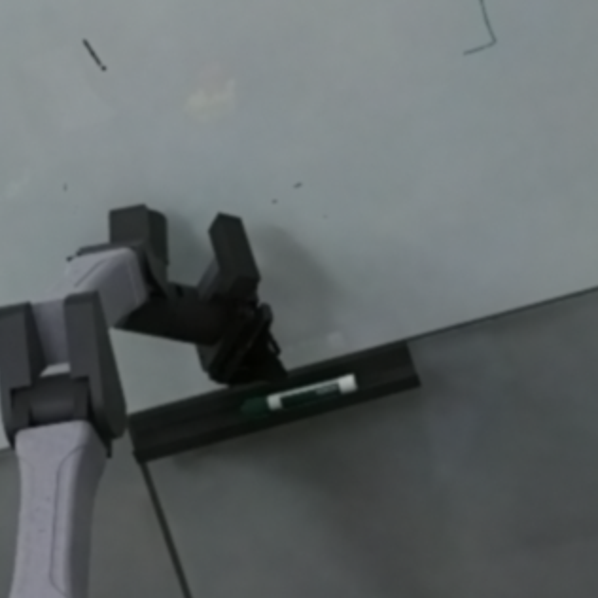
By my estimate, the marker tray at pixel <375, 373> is 221cm from the camera.
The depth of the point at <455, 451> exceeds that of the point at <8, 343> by 52cm.
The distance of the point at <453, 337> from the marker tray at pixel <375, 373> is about 9cm.
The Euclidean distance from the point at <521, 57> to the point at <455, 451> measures 45cm.
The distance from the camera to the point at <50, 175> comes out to 210cm.
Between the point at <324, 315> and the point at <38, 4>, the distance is 44cm.
